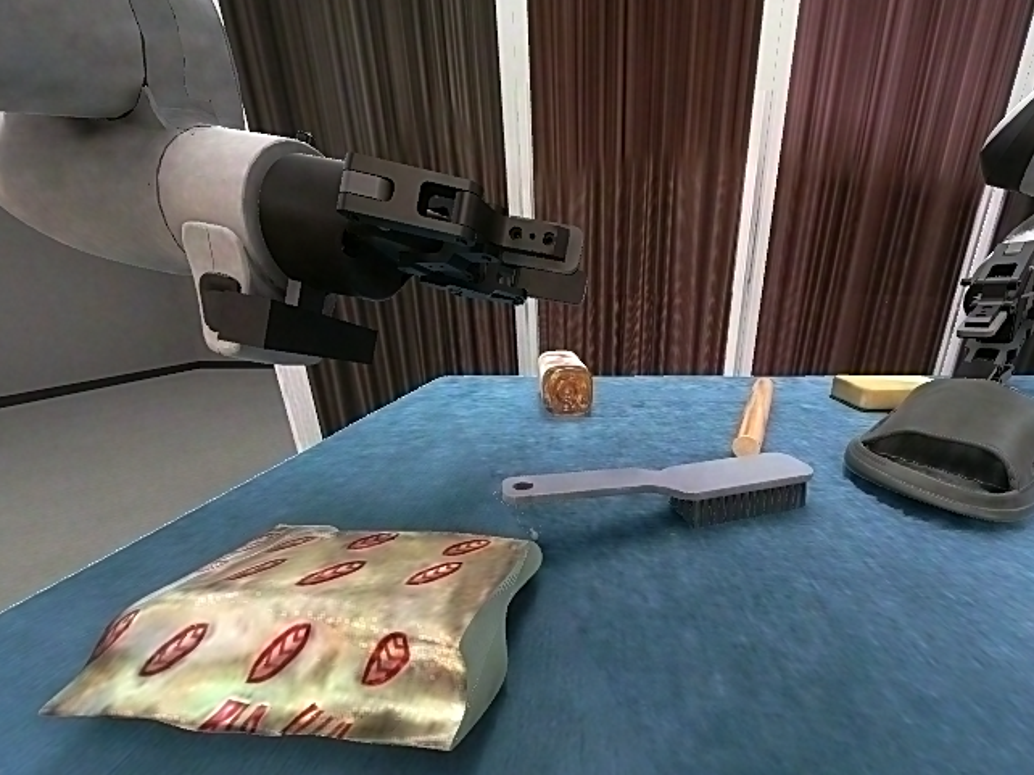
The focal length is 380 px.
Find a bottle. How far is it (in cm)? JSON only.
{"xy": [566, 377], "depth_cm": 44.4}
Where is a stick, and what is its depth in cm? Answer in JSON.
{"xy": [746, 427], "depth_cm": 34.6}
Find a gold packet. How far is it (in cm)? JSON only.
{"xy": [335, 632], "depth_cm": 12.9}
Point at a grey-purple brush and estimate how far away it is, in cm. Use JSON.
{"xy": [727, 485], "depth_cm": 23.8}
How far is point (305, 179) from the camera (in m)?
0.195
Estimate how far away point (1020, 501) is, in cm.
23.6
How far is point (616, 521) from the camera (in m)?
0.253
